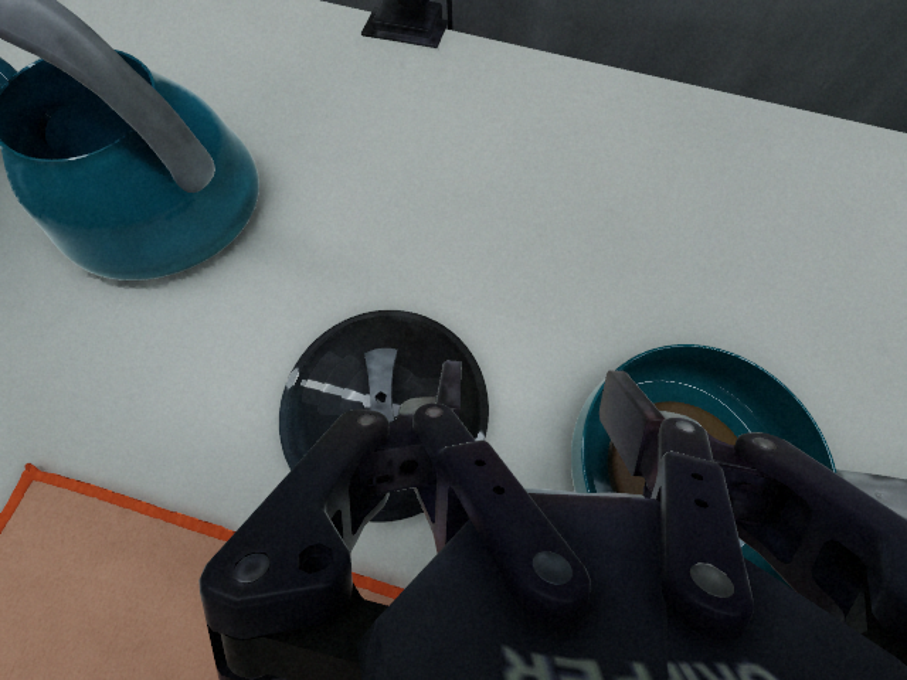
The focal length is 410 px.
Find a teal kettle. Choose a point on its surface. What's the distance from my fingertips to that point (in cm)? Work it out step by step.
Where the fingertips would meet: at (529, 382), depth ≈ 16.6 cm
Teal kettle: at (156, 159), depth ≈ 20.8 cm
Forward = object depth - fingertip depth = 20.8 - 16.6 = 4.2 cm
Right of the fingertips ≈ -18.1 cm
Down from the fingertips ≈ -10.8 cm
Straight-line distance = √(forward² + right² + down²) = √(4.2² + (-18.1)² + (-10.8)²) = 21.5 cm
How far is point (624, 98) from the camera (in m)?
0.306
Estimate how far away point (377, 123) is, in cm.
29.6
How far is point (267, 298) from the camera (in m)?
0.246
